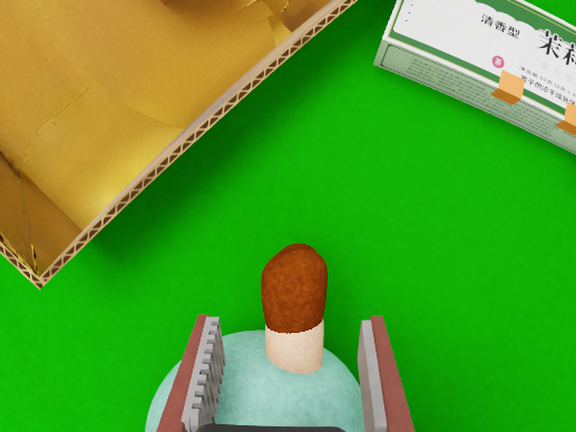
**Question:** I'd like to know the distance between the point at <447, 47> and the point at <11, 192>. (in inches) Roughly is fine. Just the number.
**Answer:** 9

**Question:** What's the camera's distance to the point at <447, 47>, in inches? Roughly is fine. Just the number.
**Answer:** 9

**Question:** depth of the point at <89, 54>
(in inches) Roughly is fine. Just the number.
**Answer:** 9

**Question:** What is the distance between the point at <437, 66> and the point at <89, 54>, measured point to point, in inches? Roughly is fine. Just the number.
**Answer:** 7

**Question:** If you measured straight from the point at <400, 58> to the point at <511, 6> with a ruler, what would you get, in inches? Roughly is fine. Just the number.
**Answer:** 3

**Question:** Does the point at <142, 35> fall at a range of less than 5.1 inches from the camera? Return a boolean.
**Answer:** False

**Question:** how far away is the point at <400, 58> from the camera in this shot
(in inches) Roughly is fine. Just the number.
**Answer:** 9

